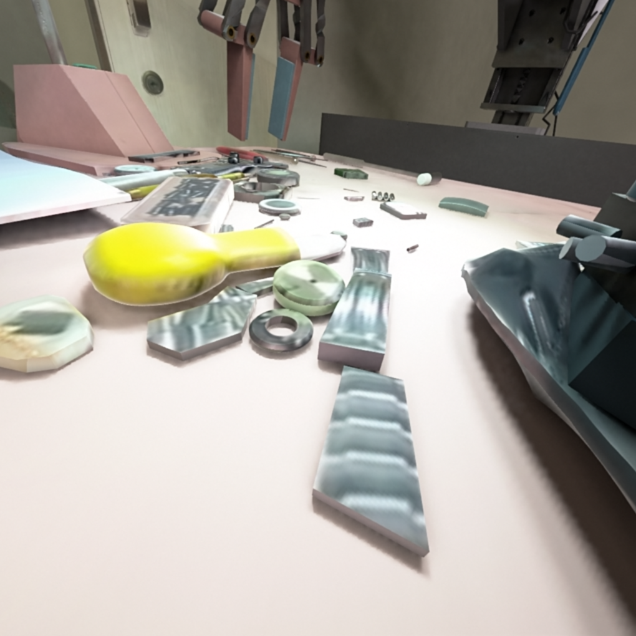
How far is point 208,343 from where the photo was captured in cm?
6.0

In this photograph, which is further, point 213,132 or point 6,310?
point 213,132

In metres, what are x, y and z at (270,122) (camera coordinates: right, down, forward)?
(-0.049, -0.197, 0.278)

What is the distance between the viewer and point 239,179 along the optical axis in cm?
19.9

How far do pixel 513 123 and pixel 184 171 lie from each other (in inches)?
34.91

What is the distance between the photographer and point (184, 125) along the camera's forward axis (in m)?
0.421

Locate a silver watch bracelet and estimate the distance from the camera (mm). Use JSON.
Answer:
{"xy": [386, 503], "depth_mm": 38}

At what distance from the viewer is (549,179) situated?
1.297 feet

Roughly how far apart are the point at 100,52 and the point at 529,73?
86.2cm

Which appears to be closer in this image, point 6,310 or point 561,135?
point 6,310

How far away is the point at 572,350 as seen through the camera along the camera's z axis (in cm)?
6.2

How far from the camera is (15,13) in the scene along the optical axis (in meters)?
0.459

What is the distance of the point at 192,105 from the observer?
41.9cm

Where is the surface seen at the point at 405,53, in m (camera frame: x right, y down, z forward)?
(0.347, -1.055, 1.096)

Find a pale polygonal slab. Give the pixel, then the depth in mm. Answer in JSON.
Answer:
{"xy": [48, 342], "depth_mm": 55}

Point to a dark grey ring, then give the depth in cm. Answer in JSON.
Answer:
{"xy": [255, 330], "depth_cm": 6.5}

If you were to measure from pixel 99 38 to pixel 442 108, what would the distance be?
5.392 feet

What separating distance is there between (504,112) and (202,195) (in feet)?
3.049

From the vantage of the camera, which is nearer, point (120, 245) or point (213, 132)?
point (120, 245)

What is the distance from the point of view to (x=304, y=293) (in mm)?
73
